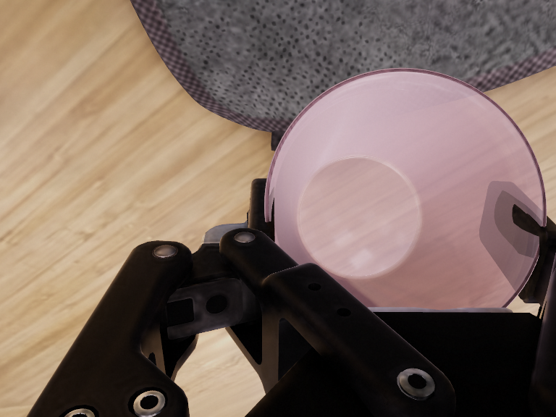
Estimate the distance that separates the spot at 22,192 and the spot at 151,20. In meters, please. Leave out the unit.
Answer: 0.11
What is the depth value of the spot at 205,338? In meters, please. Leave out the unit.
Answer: 0.34
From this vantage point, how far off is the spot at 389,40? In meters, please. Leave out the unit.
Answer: 0.20
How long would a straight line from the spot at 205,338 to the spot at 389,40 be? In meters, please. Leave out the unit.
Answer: 0.23
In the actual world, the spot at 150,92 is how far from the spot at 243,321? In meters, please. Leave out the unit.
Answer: 0.12
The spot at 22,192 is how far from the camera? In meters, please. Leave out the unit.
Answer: 0.24
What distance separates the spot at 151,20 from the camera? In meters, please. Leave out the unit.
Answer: 0.19
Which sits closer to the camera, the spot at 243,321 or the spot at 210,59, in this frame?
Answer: spot at 243,321
